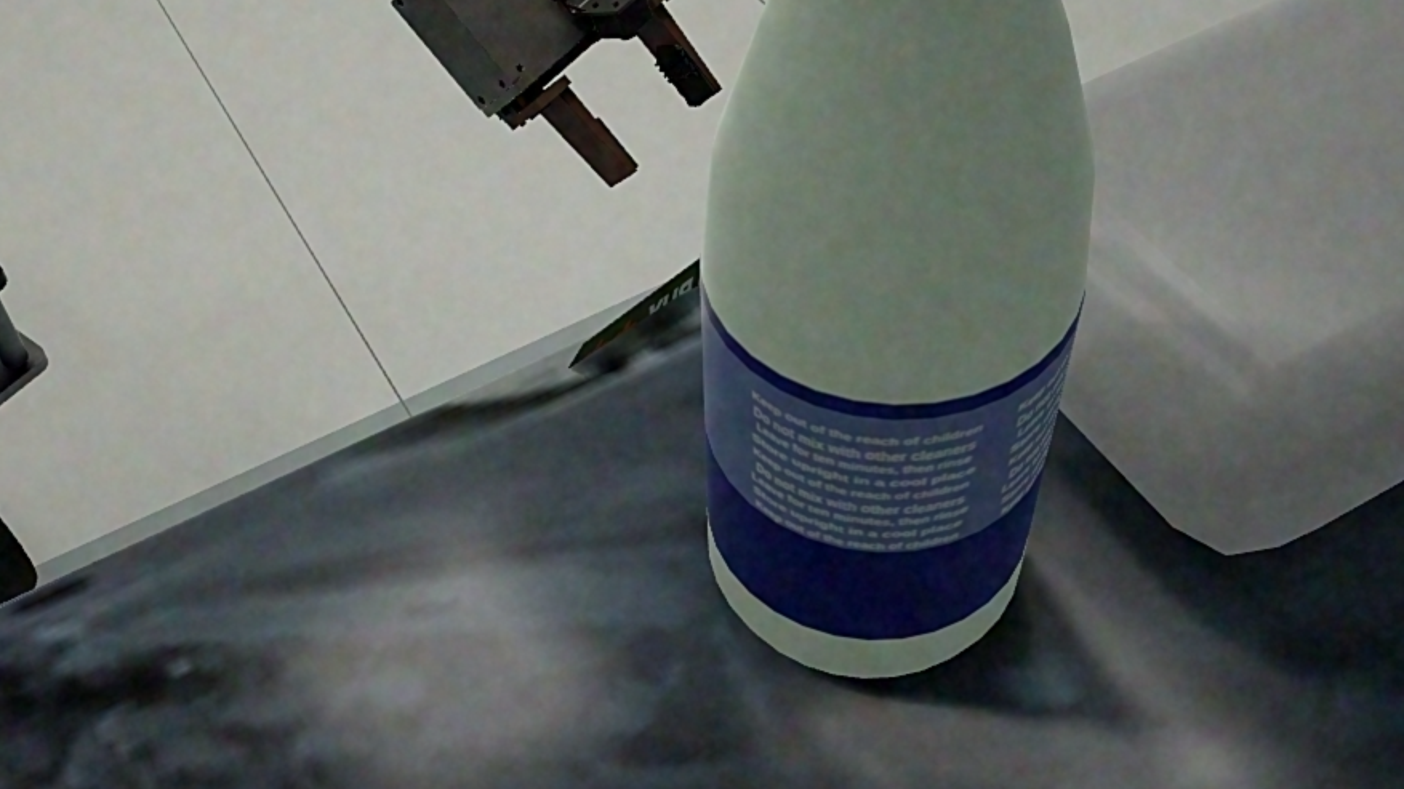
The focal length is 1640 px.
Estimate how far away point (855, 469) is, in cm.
28.7
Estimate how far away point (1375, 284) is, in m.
0.337
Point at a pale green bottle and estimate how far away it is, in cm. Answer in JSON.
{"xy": [854, 445], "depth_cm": 28.2}
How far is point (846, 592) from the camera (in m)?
0.318
